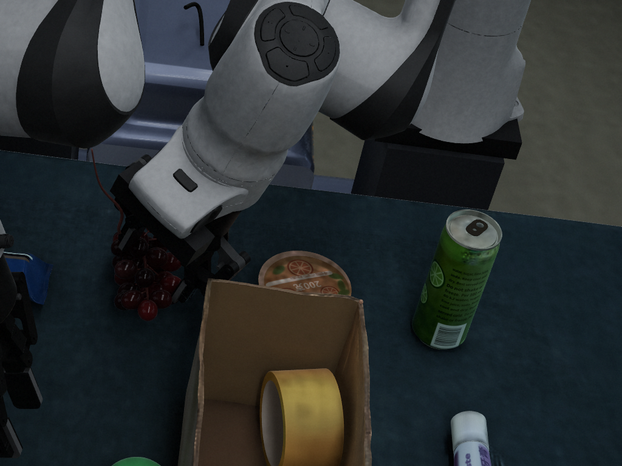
### Need depth of the green drink can @ column 467, row 236 from the camera.
Close to 1.27 m.

### Can you tell how far point column 420, row 284 is from the camera?
Roughly 1.42 m.

### Checking: how far is the yellow cylinder @ column 304, row 420 from my camera right now?
Estimated at 1.14 m.

### Who's farther from the camera here, point column 259, row 125 or point column 610, row 297?
Farther: point column 610, row 297

### Who is nearer to the camera, point column 504, row 434 or point column 358, row 41?
That would be point column 358, row 41.

### In this photo, does point column 237, row 437 lie less than 2 m from the point the shot was taken from? (Y/N)
Y.

### For this image, determine the depth of point column 226, row 253.
1.20 m from the camera.

### Taking depth into account, what's the distance between the green drink can @ column 467, row 236 and the yellow cylinder @ column 304, row 420?
roughly 0.25 m

